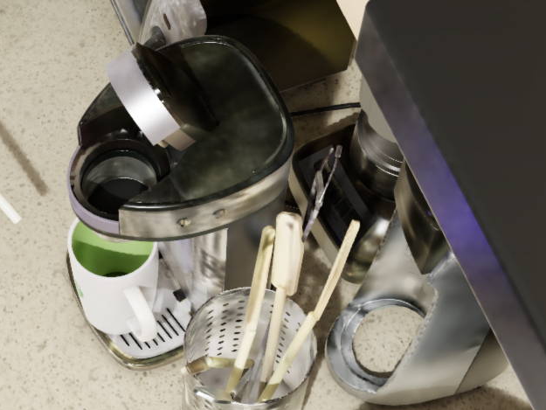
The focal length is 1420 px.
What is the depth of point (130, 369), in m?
1.460
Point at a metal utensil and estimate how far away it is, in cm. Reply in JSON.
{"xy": [307, 225], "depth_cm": 123.2}
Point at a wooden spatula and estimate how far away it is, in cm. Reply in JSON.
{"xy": [290, 249], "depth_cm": 125.8}
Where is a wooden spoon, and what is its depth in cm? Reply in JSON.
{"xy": [319, 311], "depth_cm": 126.9}
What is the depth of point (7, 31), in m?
1.637
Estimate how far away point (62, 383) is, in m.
1.459
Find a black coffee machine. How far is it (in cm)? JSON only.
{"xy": [161, 156], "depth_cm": 126.0}
